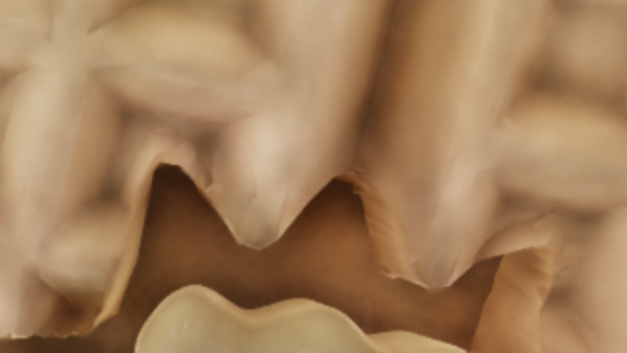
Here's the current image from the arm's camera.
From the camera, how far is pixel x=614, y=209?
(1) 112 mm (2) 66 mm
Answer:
2
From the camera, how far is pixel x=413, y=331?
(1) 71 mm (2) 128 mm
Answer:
1
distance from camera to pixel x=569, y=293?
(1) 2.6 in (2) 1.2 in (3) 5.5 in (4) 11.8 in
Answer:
1
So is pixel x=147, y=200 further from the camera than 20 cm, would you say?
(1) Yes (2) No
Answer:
2
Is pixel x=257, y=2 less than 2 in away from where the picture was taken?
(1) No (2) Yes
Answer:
1
